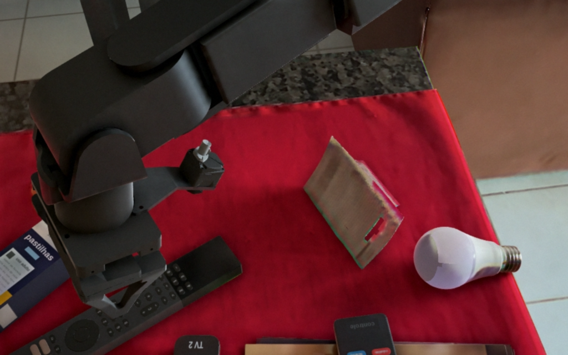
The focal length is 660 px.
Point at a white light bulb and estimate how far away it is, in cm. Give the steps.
Position in the image: (465, 252)
Endpoints: (414, 249), (497, 273)
Apparent size = sqrt((497 - 414)**2 + (273 - 249)**2) = 86 px
Actual size ~ 8.3 cm
Distance from the camera = focal length * actual size / apparent size = 660 * 8.3 / 86 = 63.7 cm
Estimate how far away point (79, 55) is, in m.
0.435
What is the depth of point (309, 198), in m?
0.710
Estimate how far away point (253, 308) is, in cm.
62.8
